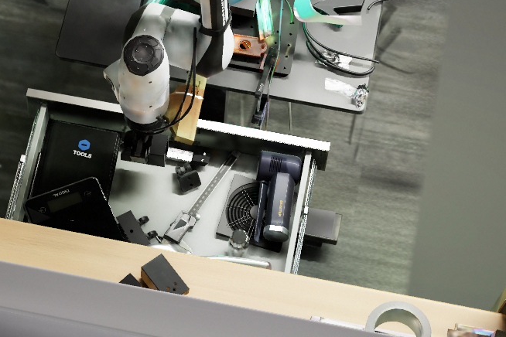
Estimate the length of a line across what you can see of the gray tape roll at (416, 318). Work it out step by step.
Physical size ≈ 9.6 cm
Edges: (369, 314), (428, 321)
Apparent size = sqrt((428 - 369)^2 + (321 - 314)^2) = 59 px
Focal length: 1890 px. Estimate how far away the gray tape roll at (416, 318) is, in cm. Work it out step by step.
Depth = focal length * physical size / apparent size = 1890 * 9.6 / 59 = 307.5 cm
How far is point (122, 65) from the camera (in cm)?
316.4
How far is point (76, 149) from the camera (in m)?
3.529
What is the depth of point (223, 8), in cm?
314.7
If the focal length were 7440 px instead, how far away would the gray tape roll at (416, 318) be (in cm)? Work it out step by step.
Depth = focal length * physical size / apparent size = 7440 * 9.6 / 59 = 1210.6 cm
